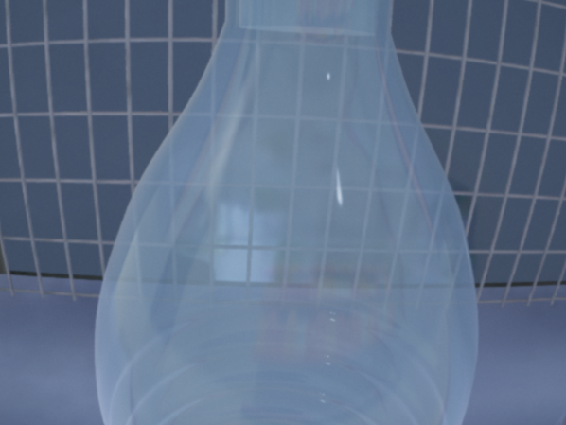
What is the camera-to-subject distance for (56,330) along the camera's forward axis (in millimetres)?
388

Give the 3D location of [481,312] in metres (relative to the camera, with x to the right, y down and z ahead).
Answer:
(0.195, 0.097, 0.459)

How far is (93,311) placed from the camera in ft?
1.371

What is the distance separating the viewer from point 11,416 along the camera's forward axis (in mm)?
296

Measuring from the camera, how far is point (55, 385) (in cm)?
33.1

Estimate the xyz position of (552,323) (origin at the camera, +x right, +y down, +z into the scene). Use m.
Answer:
(0.271, 0.109, 0.445)

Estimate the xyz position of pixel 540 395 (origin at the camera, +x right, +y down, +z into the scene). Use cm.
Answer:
(21.3, 14.7, 35.5)

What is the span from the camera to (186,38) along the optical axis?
1.129ft

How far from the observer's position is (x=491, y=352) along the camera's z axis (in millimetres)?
405

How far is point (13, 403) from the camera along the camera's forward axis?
12.07 inches

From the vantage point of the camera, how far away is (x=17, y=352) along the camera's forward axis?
1.167 ft

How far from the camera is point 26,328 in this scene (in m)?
0.384
